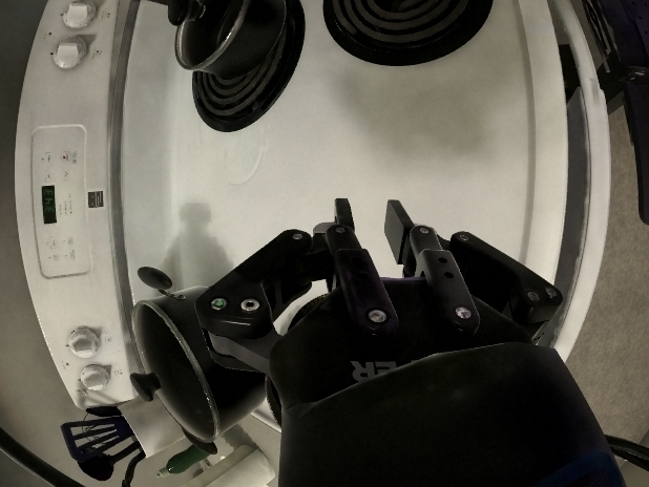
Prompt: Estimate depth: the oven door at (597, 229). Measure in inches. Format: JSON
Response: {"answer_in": 8.3}

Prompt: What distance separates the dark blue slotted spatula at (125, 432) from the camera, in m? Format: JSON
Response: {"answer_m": 0.386}

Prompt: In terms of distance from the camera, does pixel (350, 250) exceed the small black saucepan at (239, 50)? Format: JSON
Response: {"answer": false}

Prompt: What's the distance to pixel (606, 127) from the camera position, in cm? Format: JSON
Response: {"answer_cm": 18.6}

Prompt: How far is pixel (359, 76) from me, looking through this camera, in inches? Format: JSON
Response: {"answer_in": 10.3}

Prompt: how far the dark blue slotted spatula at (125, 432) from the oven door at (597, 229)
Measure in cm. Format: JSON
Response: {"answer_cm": 77.5}

